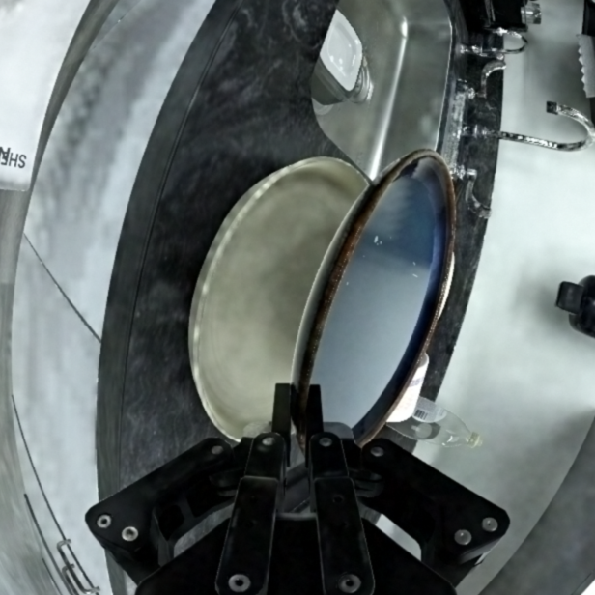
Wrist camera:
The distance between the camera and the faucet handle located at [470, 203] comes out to 512mm.
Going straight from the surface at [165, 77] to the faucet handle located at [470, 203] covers 528mm.
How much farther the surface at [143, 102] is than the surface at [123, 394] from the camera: 41mm.
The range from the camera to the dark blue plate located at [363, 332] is 186mm.
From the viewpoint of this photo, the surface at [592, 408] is 425mm away.
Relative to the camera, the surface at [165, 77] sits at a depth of 188mm.
